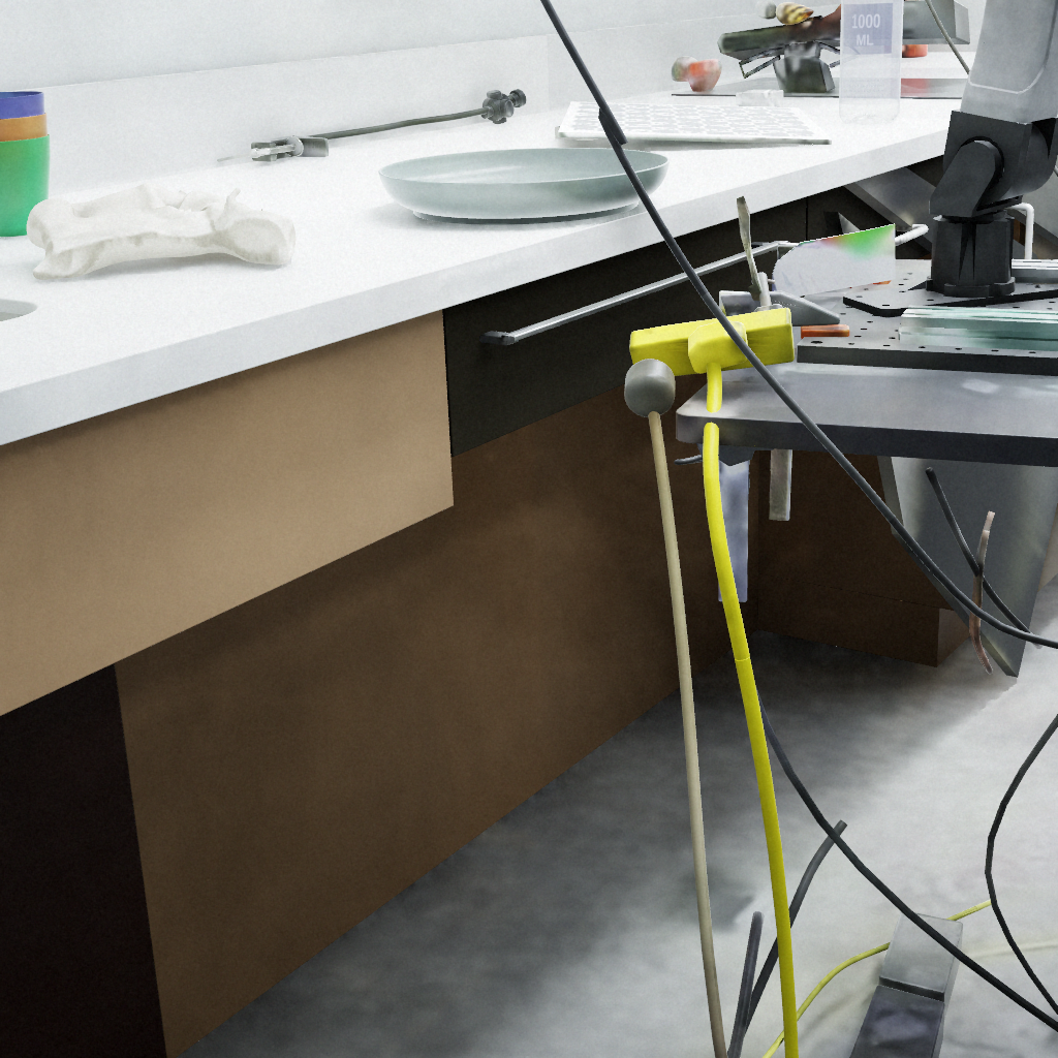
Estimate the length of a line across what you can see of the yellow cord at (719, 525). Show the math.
Real size: about 15.3 cm
Edge pixels: (706, 424), (738, 660)
Size in pixels = sqrt((738 - 706)^2 + (660 - 424)^2) = 238 px
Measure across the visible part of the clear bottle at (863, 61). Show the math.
Real size: about 7.1 cm
Edge pixels: (840, 61), (900, 63)
Size in pixels = sqrt((900 - 840)^2 + (63 - 61)^2) = 60 px
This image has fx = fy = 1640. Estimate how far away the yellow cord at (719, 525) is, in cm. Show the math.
Depth = focal length * real size / size in pixels = 1640 * 15.3 / 238 = 105.4 cm
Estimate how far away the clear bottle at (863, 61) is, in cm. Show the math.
Depth = focal length * real size / size in pixels = 1640 * 7.1 / 60 = 194.1 cm
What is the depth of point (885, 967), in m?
1.72
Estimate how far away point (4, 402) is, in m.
0.86
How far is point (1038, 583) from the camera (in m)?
2.50
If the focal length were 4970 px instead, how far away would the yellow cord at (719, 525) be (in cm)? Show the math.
Depth = focal length * real size / size in pixels = 4970 * 15.3 / 238 = 319.5 cm
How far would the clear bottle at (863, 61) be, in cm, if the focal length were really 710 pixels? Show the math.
Depth = focal length * real size / size in pixels = 710 * 7.1 / 60 = 84.0 cm
